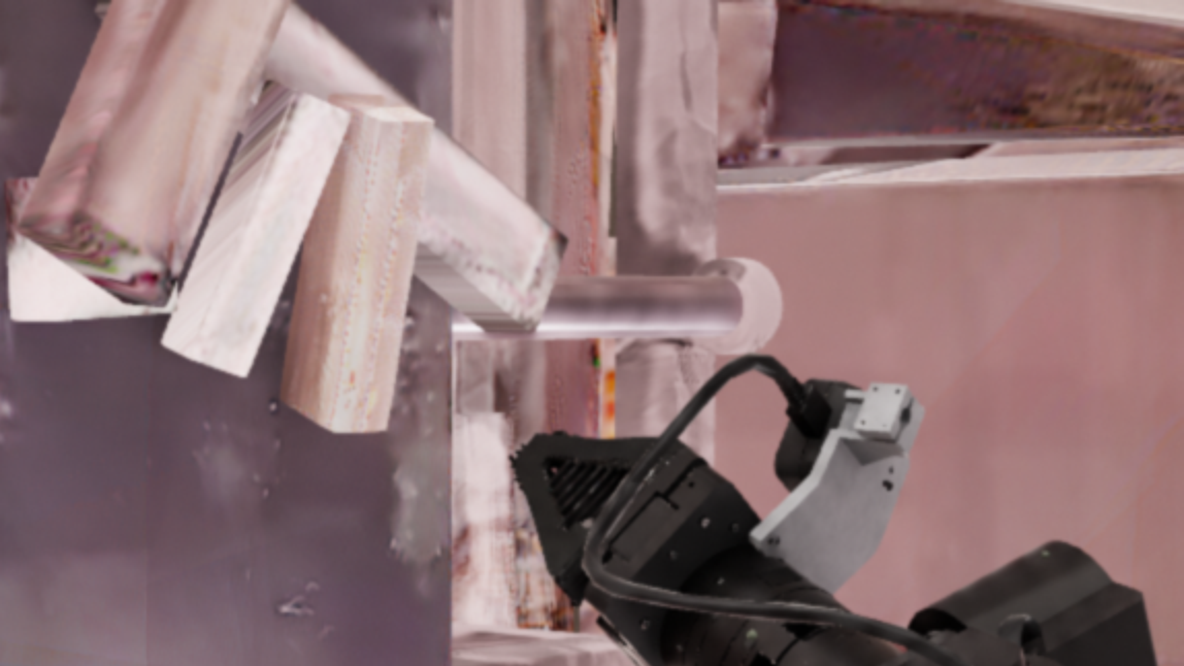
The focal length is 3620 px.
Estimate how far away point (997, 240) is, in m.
2.394
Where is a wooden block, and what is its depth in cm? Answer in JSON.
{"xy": [139, 227], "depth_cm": 137.1}
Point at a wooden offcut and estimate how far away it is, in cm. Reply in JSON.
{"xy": [302, 130], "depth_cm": 143.0}
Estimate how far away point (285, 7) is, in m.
1.412
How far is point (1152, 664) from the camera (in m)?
1.257
